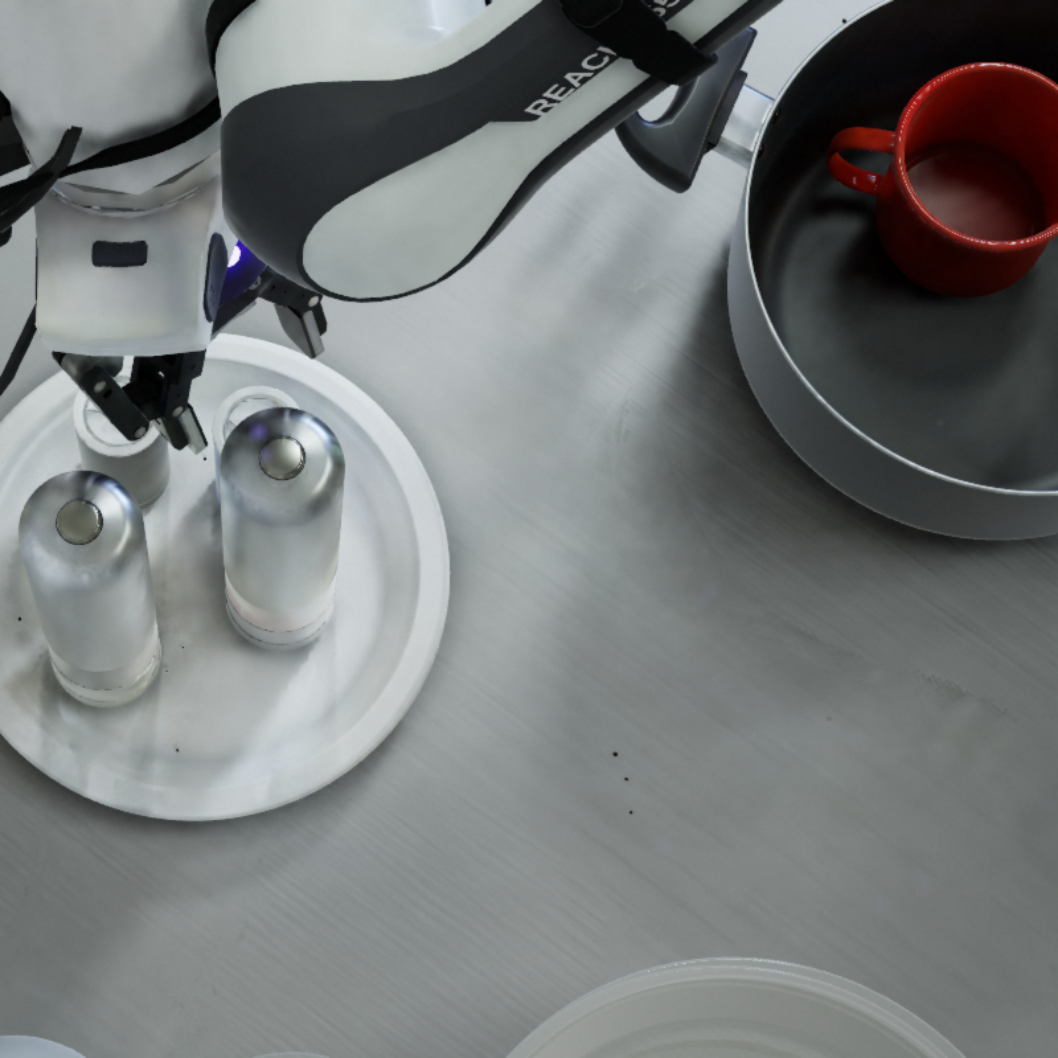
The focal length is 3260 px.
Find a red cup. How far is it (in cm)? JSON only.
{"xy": [963, 156], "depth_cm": 154.1}
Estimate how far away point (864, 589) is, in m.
1.490
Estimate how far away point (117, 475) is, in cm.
144.6
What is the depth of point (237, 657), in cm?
148.3
